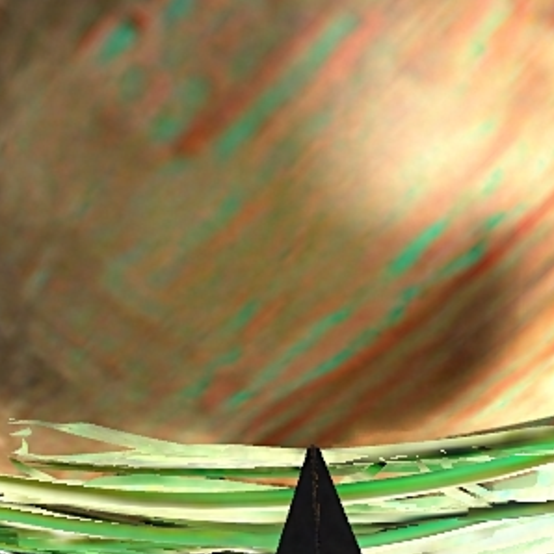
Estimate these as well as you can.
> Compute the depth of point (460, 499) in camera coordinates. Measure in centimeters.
Depth: 10.7 cm.
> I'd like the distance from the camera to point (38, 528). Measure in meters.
Maybe 0.121 m.
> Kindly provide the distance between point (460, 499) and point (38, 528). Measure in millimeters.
It's about 107 mm.
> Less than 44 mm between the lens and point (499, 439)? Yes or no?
no
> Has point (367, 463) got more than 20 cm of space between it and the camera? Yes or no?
no
